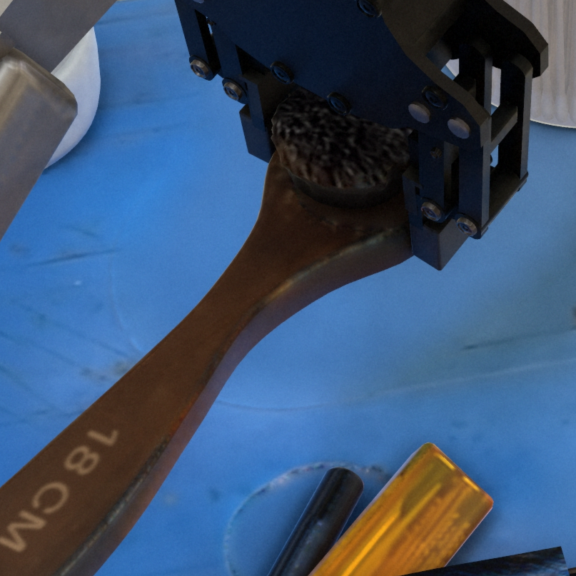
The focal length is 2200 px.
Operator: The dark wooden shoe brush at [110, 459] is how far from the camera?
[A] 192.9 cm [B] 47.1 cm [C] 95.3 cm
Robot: [B] 47.1 cm
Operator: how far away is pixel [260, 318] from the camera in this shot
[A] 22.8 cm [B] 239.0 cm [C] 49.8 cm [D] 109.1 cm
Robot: [C] 49.8 cm
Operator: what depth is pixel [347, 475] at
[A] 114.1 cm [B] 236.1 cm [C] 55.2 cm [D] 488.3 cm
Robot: [C] 55.2 cm
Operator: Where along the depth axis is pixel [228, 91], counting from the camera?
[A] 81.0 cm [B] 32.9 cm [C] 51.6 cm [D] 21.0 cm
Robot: [C] 51.6 cm
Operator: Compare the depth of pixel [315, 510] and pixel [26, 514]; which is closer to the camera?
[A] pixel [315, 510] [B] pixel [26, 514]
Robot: [B] pixel [26, 514]
